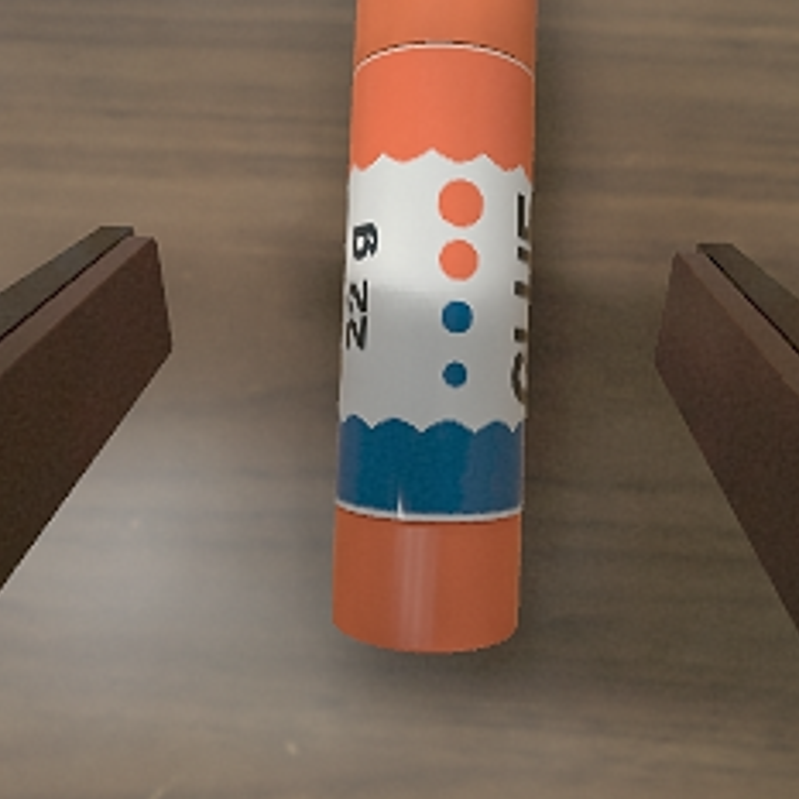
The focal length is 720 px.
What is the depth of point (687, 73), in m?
0.123
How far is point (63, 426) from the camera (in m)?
0.063
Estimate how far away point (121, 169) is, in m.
0.123
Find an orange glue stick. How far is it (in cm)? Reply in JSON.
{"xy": [450, 588], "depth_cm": 9.2}
